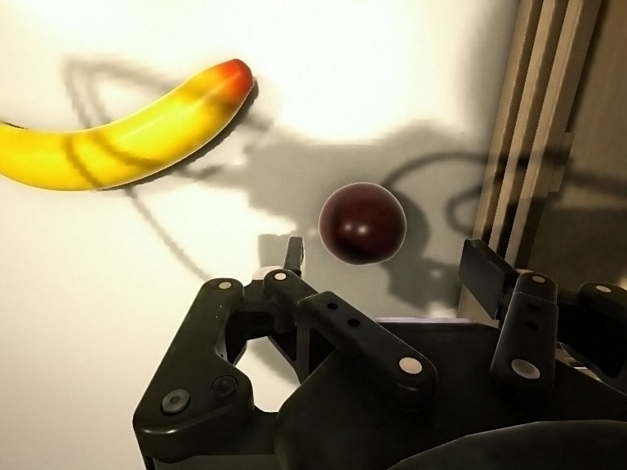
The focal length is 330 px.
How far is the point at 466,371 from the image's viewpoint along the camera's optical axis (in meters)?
0.079

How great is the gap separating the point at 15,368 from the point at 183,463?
1.072 feet

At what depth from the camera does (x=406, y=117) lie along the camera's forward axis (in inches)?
8.33

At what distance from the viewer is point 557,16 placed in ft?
0.534

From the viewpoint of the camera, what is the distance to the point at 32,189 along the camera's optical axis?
8.97 inches

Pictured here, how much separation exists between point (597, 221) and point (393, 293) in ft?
0.493

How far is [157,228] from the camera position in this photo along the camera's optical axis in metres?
0.238

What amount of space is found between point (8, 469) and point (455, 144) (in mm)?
515

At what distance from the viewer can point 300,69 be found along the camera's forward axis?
0.660ft

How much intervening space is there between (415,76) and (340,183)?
0.263 ft

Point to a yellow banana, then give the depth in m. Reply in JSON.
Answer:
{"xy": [189, 127], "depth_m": 0.181}

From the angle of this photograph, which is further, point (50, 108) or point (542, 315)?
point (50, 108)

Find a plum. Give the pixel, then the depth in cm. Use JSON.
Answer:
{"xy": [353, 212], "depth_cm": 18.8}

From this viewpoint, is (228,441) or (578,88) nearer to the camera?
(228,441)

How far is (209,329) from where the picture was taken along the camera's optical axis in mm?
89

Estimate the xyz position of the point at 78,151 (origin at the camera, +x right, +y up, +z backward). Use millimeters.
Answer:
(-131, 47, -183)

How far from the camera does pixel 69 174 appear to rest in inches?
7.39

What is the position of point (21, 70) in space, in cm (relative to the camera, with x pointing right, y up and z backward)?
(-17.9, 10.1, -20.1)

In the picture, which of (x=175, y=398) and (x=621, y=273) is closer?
(x=175, y=398)
